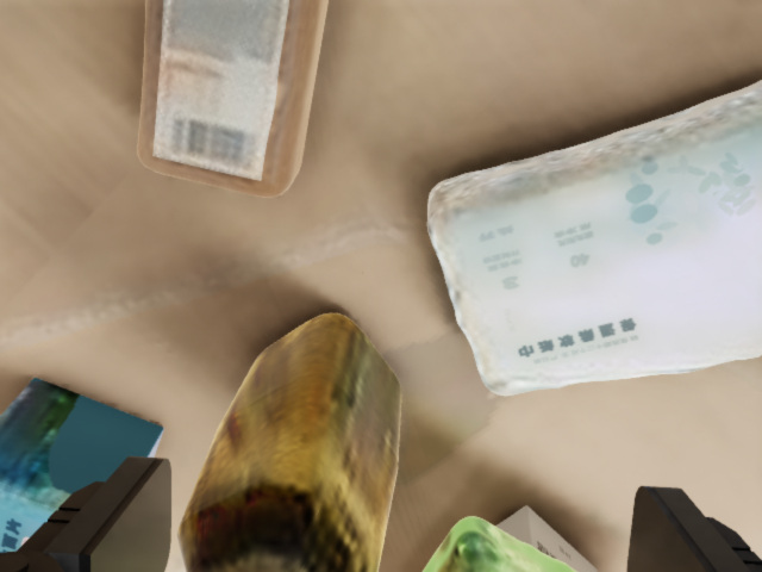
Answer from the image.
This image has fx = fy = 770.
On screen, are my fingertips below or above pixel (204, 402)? The fingertips appear below pixel (204, 402) in the image.
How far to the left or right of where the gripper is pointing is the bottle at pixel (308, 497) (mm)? 29 millimeters left, approximately.
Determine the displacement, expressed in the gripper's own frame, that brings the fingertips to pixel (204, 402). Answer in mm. Shift 98 millimeters left, 57 millimeters down and 229 millimeters forward.
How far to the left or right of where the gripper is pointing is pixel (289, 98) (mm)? 39 millimeters left, approximately.
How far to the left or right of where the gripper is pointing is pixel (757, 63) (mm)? 135 millimeters right, approximately.
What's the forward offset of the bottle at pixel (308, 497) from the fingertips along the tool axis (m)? That'd be 0.094 meters.
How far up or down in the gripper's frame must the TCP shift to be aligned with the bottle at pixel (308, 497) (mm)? Go 43 millimeters down.
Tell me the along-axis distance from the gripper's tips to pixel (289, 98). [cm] 13.8 centimeters in the pointing direction.
